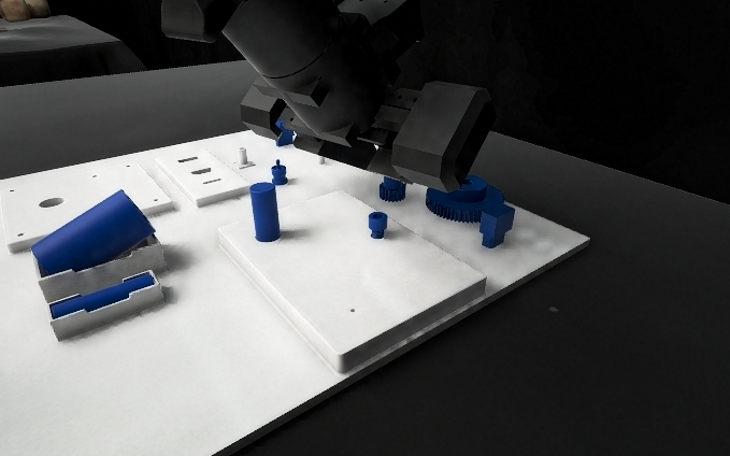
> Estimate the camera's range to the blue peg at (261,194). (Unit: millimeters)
280
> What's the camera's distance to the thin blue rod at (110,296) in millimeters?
249
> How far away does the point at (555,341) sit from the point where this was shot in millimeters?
246
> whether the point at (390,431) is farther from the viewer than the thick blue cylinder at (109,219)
no
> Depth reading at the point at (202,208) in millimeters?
369
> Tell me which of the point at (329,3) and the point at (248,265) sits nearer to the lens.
point at (329,3)
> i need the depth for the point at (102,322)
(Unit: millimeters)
247
